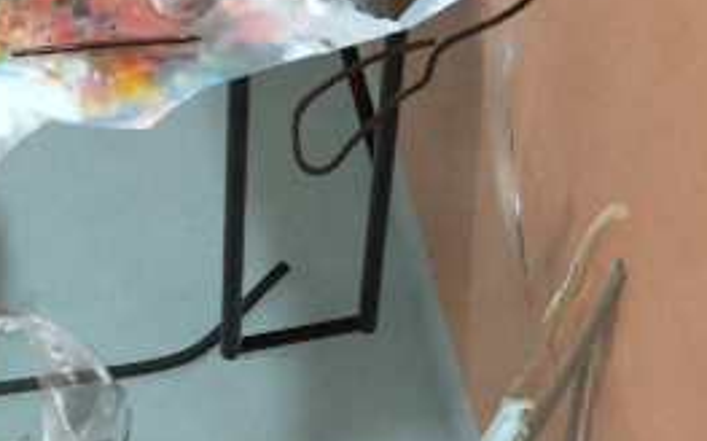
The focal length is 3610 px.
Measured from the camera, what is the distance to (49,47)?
3.194 m

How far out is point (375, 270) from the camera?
3.771 m

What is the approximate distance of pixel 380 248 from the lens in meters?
3.734

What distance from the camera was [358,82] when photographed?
366.1 cm

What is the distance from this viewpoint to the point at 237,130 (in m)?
3.460
